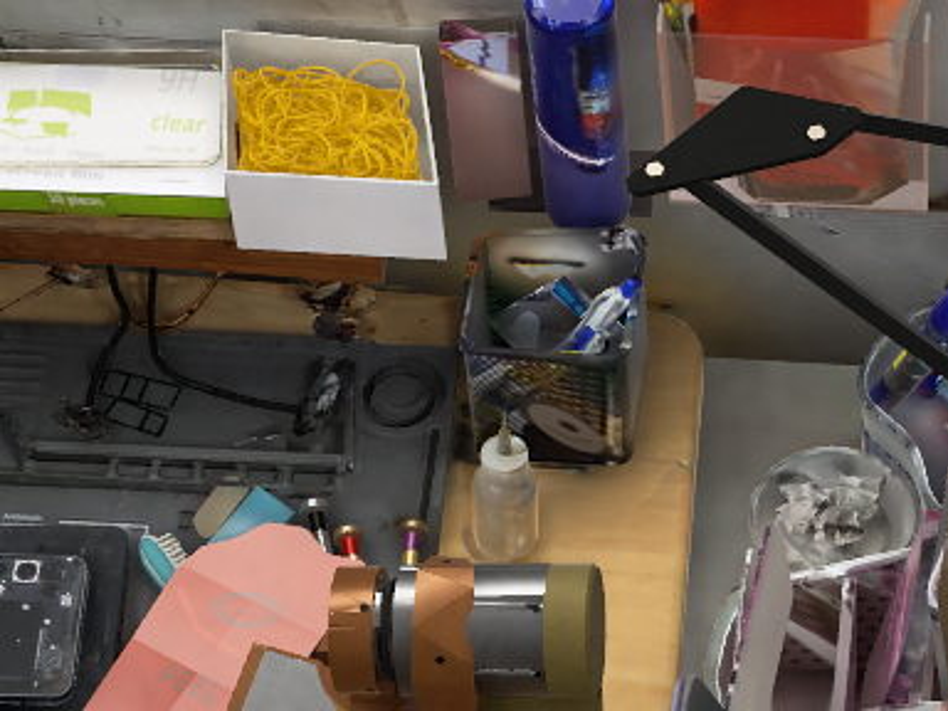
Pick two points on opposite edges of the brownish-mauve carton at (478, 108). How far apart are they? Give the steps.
Physical size: about 3.4 cm
Endpoints: (447, 111), (522, 104)
Size in the image = sqrt((522 - 447)^2 + (111 - 104)^2) = 75 px
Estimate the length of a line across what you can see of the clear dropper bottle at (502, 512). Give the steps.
Physical size: about 2.9 cm
Endpoints: (474, 514), (538, 511)
Size in the image = sqrt((538 - 474)^2 + (514 - 511)^2) = 64 px
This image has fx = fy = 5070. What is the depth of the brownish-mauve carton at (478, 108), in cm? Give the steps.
Depth = focal length * physical size / size in the image = 5070 * 3.4 / 75 = 229.8 cm
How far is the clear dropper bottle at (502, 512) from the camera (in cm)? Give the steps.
Depth = focal length * physical size / size in the image = 5070 * 2.9 / 64 = 229.7 cm
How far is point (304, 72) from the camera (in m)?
2.242
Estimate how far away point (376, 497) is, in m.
2.316
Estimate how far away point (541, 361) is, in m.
2.259
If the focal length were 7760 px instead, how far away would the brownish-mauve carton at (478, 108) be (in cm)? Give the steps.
Depth = focal length * physical size / size in the image = 7760 * 3.4 / 75 = 351.8 cm
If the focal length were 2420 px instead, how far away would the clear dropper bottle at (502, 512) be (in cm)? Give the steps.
Depth = focal length * physical size / size in the image = 2420 * 2.9 / 64 = 109.7 cm
